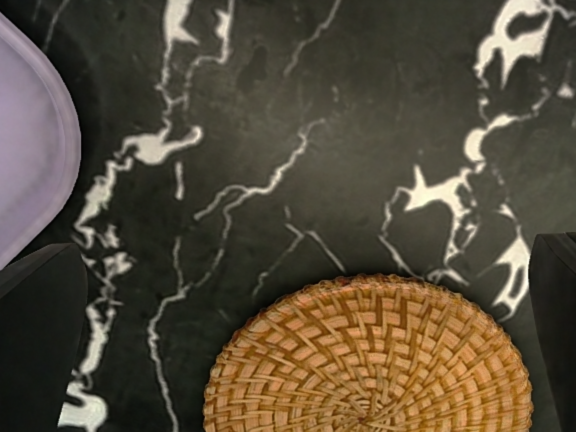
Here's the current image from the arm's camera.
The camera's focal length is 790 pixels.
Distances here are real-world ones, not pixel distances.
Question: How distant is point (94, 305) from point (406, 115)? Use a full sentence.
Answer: Point (406, 115) and point (94, 305) are 113 millimetres apart.

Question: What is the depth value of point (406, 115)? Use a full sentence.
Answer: The picture puts point (406, 115) at a depth of 222 millimetres.

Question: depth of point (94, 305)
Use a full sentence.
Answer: The estimated depth of point (94, 305) from the camera is 248 millimetres.

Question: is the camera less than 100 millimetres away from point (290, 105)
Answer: No

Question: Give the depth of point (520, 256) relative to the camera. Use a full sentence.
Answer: Relative to the camera, point (520, 256) sits at a depth of 241 millimetres.

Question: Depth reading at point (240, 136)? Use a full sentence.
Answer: Along the camera's viewing axis, point (240, 136) is 225 millimetres out.

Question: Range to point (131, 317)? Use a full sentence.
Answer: Point (131, 317) has a depth from the camera of 250 millimetres.

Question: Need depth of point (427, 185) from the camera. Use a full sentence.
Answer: The estimated depth of point (427, 185) from the camera is 231 millimetres.

